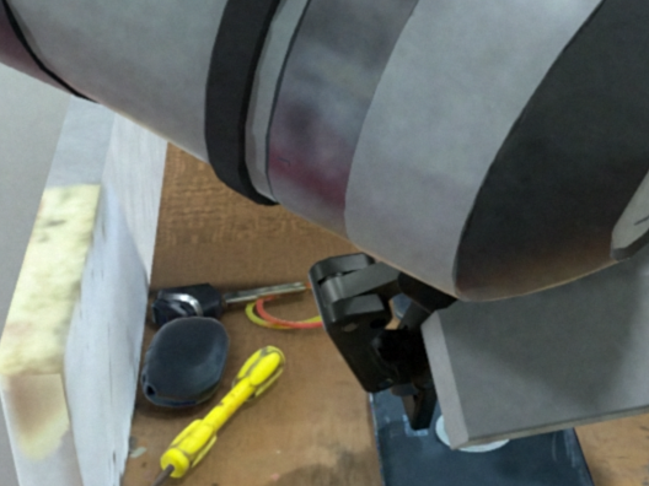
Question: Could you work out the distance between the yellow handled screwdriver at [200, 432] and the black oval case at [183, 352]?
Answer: 5.5 cm

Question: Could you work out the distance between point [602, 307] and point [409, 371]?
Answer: 15.4 cm

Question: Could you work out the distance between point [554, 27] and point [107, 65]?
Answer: 9.7 cm

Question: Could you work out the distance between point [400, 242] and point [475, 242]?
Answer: 1.7 cm

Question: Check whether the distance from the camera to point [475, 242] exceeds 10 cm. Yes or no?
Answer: Yes

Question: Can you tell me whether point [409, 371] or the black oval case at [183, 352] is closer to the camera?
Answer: Point [409, 371]

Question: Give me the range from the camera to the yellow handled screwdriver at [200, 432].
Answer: 56.1 cm

